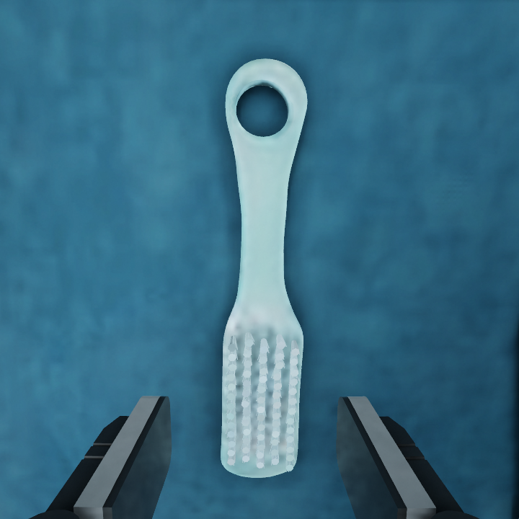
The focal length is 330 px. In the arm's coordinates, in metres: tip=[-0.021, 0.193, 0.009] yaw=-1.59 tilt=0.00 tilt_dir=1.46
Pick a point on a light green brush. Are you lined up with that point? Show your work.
Light green brush: pixel (262, 425)
Going straight down, the gripper lands at: (253, 366)
Offset right in the picture ≈ 0.003 m
Offset up in the picture ≈ -0.020 m
Picture right, in the arm's axes = (cos(yaw), sin(yaw)) = (cos(-1.59), sin(-1.59)) = (-0.019, -1.000)
Picture up, in the arm's axes = (-sin(yaw), cos(yaw)) = (1.000, -0.019)
Move = offset right * picture right + offset up * picture up = 0.003 * (-0.019, -1.000) + (-0.020) * (1.000, -0.019) = (-0.020, -0.003) m
Target = tip + move = (-0.021, 0.193) + (-0.020, -0.003) = (-0.041, 0.190) m
Length of the move = sqrt((-0.020)^2 + (-0.003)^2) = 0.02022 m
Lined up (within 0.02 m)? 0.02022 >= 0.02, so no
